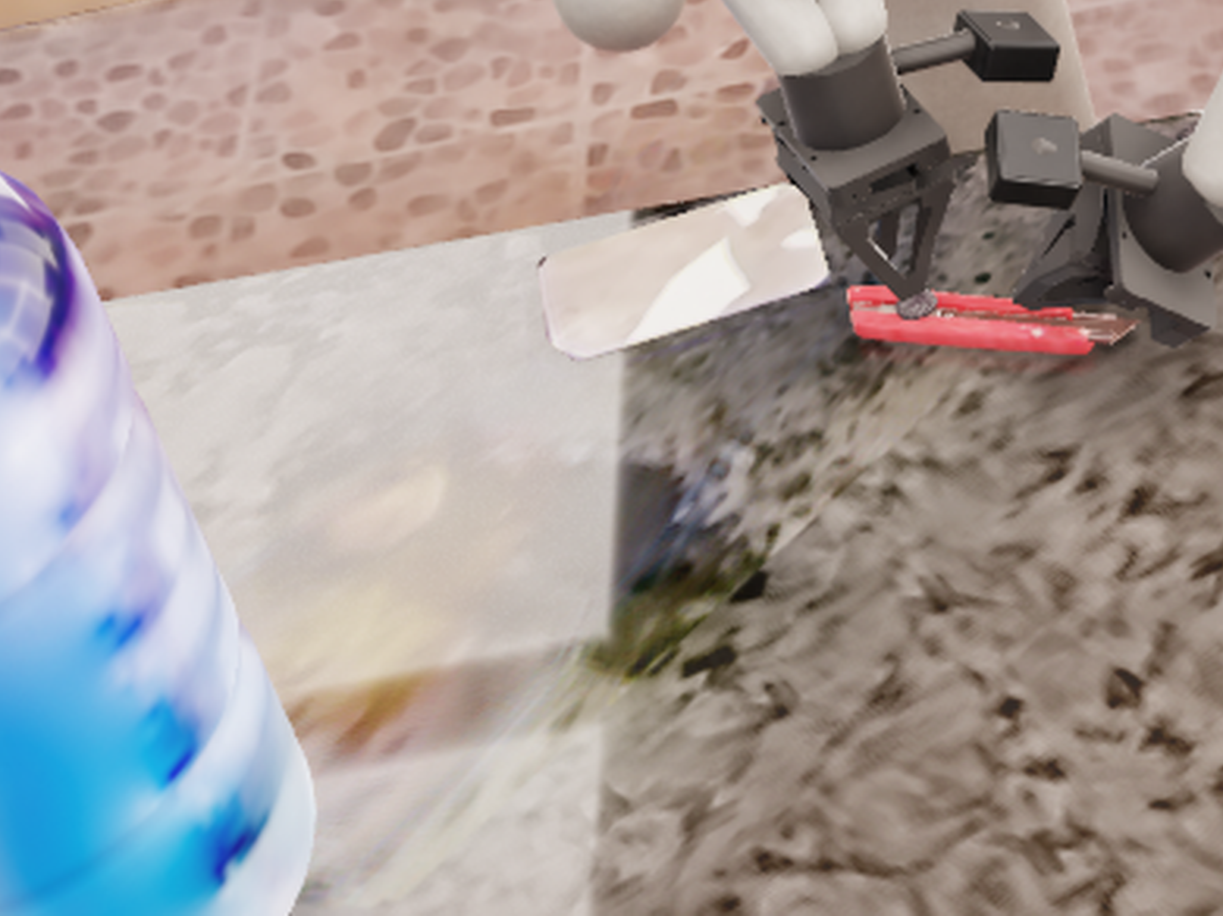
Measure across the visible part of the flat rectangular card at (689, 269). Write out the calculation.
Actual size ≈ 15.2 cm
Edge pixels: (542, 315), (814, 231)
Size in pixels = √((814 - 542)² + (315 - 231)²) = 285 px
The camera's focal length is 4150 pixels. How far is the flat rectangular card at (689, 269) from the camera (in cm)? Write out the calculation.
Depth = focal length × actual size / size in pixels = 4150 × 15.2 / 285 = 221.3 cm
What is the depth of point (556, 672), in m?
1.991
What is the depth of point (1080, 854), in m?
1.814
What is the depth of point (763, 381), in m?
2.131
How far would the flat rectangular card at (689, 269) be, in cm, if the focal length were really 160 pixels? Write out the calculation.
Depth = focal length × actual size / size in pixels = 160 × 15.2 / 285 = 8.5 cm
